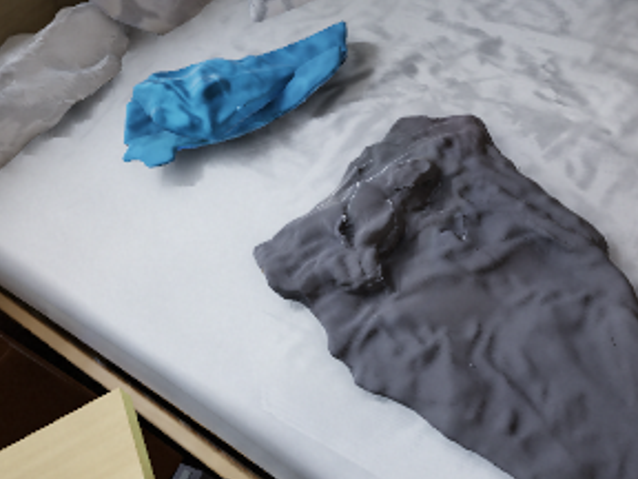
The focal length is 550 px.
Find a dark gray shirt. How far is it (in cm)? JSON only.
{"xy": [530, 284], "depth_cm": 53.9}
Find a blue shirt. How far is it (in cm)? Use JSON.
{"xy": [213, 85], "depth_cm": 68.7}
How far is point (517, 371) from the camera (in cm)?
49.1
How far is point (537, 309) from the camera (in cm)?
51.8
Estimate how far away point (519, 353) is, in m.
0.495
